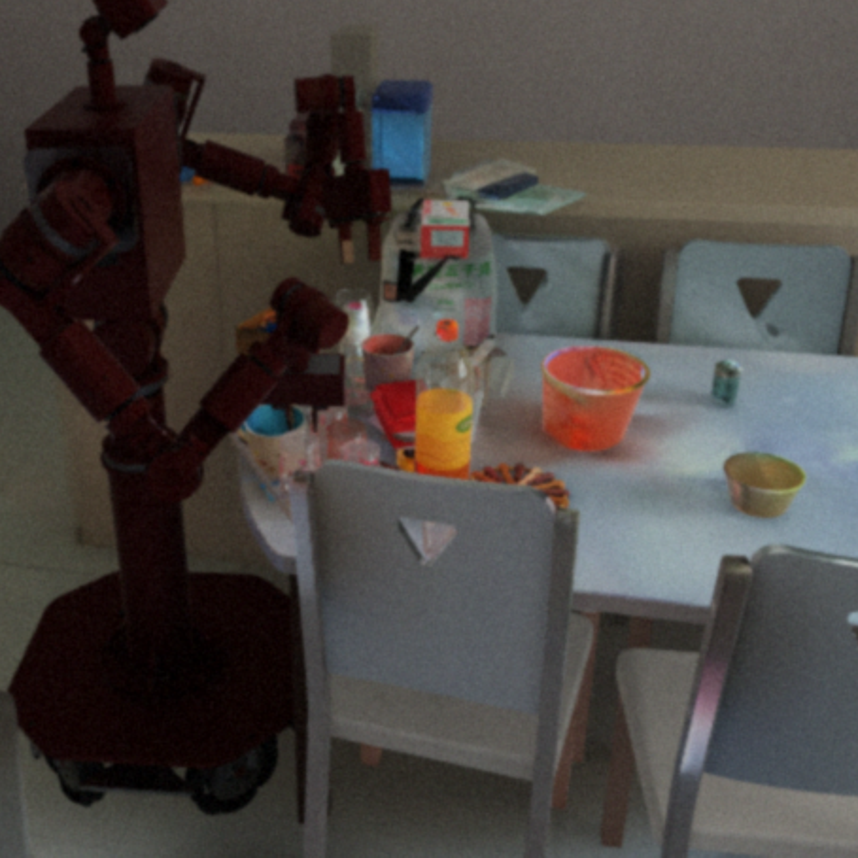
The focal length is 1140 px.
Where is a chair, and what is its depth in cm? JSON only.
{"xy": [499, 651], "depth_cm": 158.9}
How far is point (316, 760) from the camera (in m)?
1.796
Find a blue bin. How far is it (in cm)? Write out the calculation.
Location: (399, 101)
Endpoints: (402, 79), (402, 188)
Apparent span = 188 - 79 = 109 px
Actual span ~ 22.7 cm
Depth = focal length * actual span / apparent span = 1140 * 22.7 / 109 = 237.4 cm
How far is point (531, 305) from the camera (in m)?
2.328
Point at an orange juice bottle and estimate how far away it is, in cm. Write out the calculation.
Location: (452, 420)
Endpoints: (415, 407), (472, 408)
Apparent span = sqrt((472 - 415)**2 + (408 - 407)**2) = 57 px
Actual span ~ 8.4 cm
Depth = focal length * actual span / apparent span = 1140 * 8.4 / 57 = 168.0 cm
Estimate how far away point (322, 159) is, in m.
2.141
